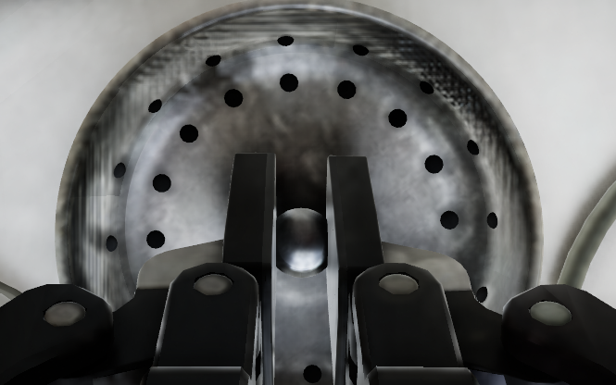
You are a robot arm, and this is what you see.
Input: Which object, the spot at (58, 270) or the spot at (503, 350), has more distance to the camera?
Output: the spot at (58, 270)
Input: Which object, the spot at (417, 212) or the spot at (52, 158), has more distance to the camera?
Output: the spot at (52, 158)
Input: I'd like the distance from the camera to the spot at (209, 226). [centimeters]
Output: approximately 18.5 centimeters
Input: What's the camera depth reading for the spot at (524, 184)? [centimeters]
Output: approximately 16.5 centimeters
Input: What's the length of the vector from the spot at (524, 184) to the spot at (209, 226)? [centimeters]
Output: approximately 5.7 centimeters
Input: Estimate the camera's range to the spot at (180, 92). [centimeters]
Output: approximately 18.0 centimeters
